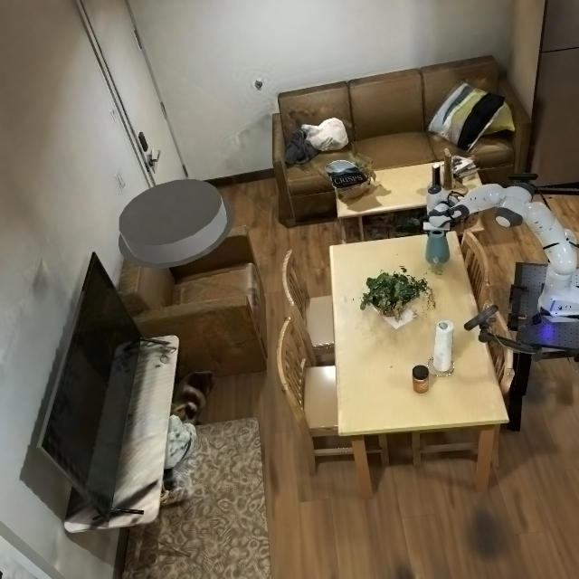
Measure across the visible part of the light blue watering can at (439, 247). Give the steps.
Actual size ≈ 11.8 cm
Edge pixels: (426, 247), (448, 247)
Apparent size = 448 - 426 = 22 px
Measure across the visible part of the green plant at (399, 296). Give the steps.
Actual size ≈ 22.4 cm
Edge pixels: (395, 317), (404, 275)
Apparent size = √((404 - 395)² + (317 - 275)²) = 43 px
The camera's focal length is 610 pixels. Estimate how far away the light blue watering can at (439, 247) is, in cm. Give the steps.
Depth = focal length × actual size / apparent size = 610 × 11.8 / 22 = 327.2 cm
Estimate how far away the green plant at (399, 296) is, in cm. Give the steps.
Depth = focal length × actual size / apparent size = 610 × 22.4 / 43 = 317.8 cm
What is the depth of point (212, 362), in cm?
393.2
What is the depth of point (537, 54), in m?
4.126
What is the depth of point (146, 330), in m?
3.693
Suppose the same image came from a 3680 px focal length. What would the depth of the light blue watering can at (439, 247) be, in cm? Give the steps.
Depth = focal length × actual size / apparent size = 3680 × 11.8 / 22 = 1973.8 cm
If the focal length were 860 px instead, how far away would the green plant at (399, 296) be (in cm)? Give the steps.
Depth = focal length × actual size / apparent size = 860 × 22.4 / 43 = 448.0 cm
